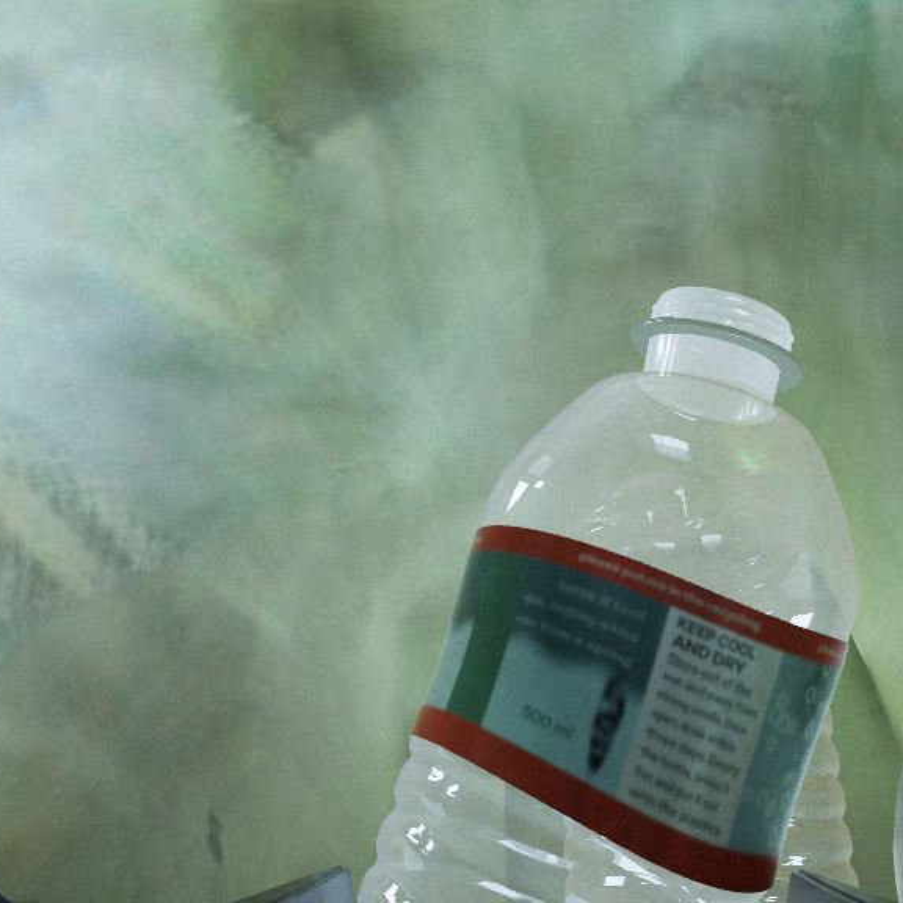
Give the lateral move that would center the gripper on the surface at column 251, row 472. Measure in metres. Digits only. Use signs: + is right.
-0.058

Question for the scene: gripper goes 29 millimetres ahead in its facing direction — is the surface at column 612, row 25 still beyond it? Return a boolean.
true

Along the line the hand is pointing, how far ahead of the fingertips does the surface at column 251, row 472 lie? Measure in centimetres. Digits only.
3.7

